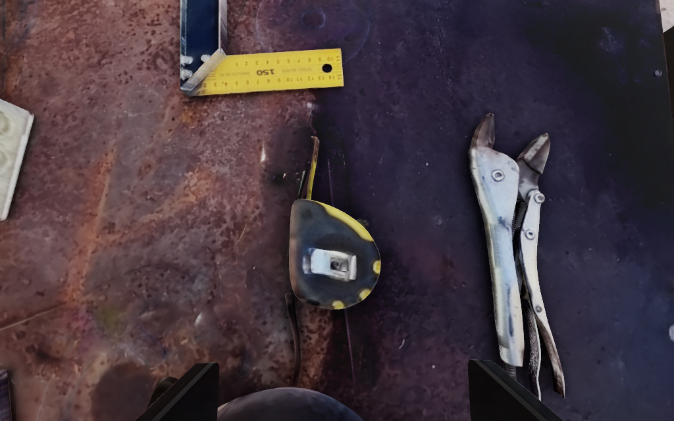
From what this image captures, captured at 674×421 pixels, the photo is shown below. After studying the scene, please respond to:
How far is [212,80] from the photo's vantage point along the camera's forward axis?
0.733 ft

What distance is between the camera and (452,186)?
212 millimetres

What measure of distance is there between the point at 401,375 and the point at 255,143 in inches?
9.15

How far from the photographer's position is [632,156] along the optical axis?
214 millimetres

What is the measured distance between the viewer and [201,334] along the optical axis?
197 mm

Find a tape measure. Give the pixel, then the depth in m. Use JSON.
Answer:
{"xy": [337, 276], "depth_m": 0.166}

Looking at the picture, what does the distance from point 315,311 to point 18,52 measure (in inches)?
15.06

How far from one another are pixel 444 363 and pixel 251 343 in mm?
157

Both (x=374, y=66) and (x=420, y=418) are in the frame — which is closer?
(x=420, y=418)

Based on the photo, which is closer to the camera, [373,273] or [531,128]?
[373,273]

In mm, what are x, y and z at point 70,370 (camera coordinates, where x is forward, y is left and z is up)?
(195, 217, -130)

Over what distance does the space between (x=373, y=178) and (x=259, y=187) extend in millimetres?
102

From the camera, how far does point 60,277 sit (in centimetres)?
20.5

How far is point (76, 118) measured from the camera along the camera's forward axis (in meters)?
0.23

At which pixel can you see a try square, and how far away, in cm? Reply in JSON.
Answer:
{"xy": [196, 44], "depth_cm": 22.4}

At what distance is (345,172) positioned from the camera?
0.21 m

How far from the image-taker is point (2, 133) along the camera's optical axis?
20.4cm

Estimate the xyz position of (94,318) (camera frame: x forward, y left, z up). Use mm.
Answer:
(200, 202, -90)

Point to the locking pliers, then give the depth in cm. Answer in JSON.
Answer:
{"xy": [513, 286], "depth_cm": 18.5}

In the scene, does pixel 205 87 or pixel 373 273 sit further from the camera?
pixel 205 87
